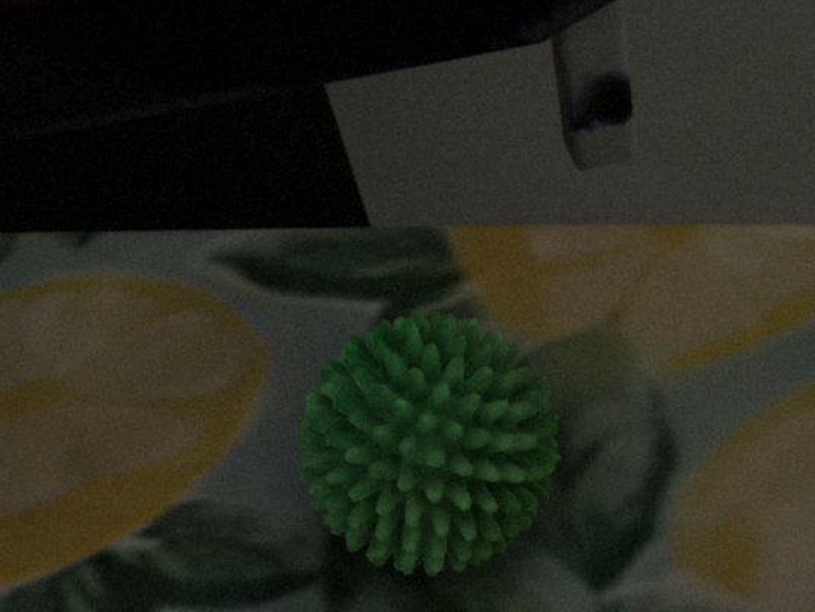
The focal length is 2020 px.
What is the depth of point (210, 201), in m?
1.166
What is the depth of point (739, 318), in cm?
34.9
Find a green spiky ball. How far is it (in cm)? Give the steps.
Position in the image: (418, 398)
Edges: (366, 555), (493, 330)
Size in the image = √((493 - 366)² + (555 - 330)²) = 258 px
Physical size ≈ 3.8 cm
Depth = focal length × physical size / size in the image = 2020 × 3.8 / 258 = 29.8 cm
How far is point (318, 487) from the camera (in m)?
0.294
